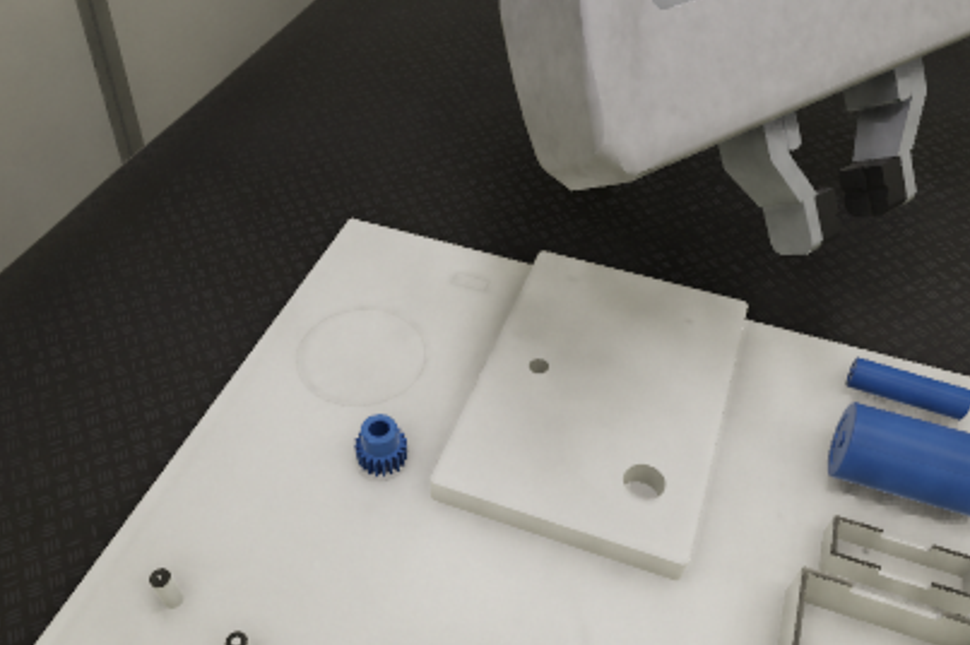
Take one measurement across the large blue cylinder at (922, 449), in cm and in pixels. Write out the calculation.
Physical span ≈ 3.2 cm
Opposite edges: (909, 497), (931, 421)
Apparent span = √((931 - 909)² + (497 - 421)²) = 79 px
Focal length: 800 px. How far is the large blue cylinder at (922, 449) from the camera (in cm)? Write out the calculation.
Distance = focal length · physical span / apparent span = 800 · 3.2 / 79 = 32.4 cm
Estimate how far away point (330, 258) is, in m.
0.43
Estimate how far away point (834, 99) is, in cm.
54.0
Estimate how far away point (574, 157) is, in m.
0.23
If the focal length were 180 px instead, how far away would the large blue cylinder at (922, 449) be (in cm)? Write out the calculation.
Distance = focal length · physical span / apparent span = 180 · 3.2 / 79 = 7.3 cm
